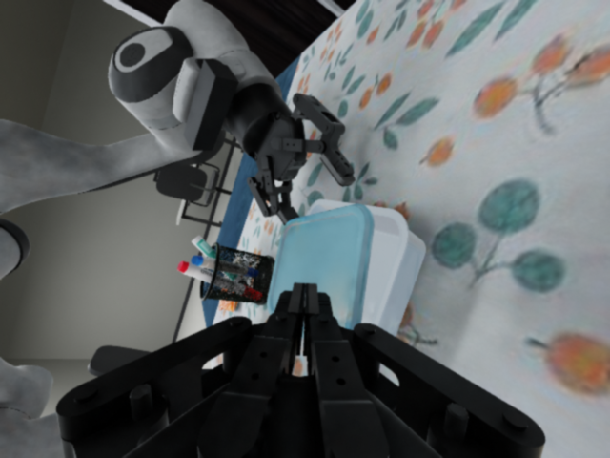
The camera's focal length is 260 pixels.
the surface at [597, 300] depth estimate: 5 inches
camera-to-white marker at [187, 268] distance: 13 inches
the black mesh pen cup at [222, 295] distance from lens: 15 inches
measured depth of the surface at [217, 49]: 12 inches
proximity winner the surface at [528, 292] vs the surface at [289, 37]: the surface at [528, 292]
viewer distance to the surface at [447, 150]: 8 inches
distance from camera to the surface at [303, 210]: 15 inches
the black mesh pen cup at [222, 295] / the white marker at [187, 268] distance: 3 inches
